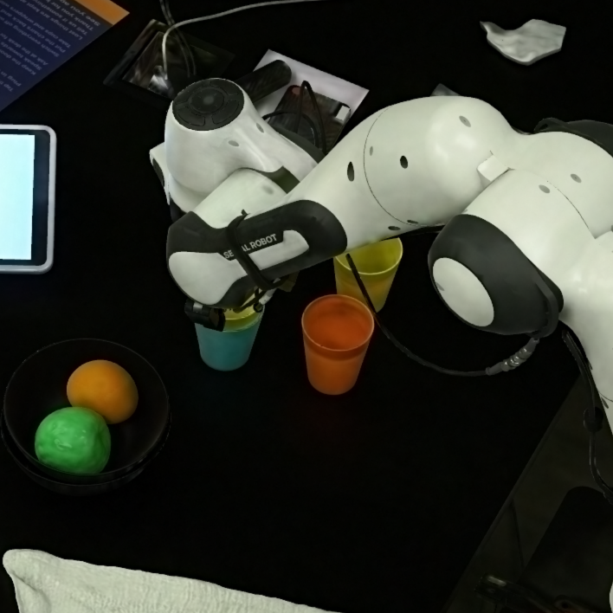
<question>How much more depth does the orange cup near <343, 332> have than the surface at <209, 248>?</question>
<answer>About 47 centimeters.</answer>
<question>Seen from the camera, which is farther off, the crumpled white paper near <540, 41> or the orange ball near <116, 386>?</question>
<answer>The crumpled white paper.</answer>
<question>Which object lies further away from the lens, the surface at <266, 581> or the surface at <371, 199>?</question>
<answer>The surface at <266, 581>.</answer>
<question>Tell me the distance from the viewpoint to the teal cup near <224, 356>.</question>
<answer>About 291 centimeters.</answer>
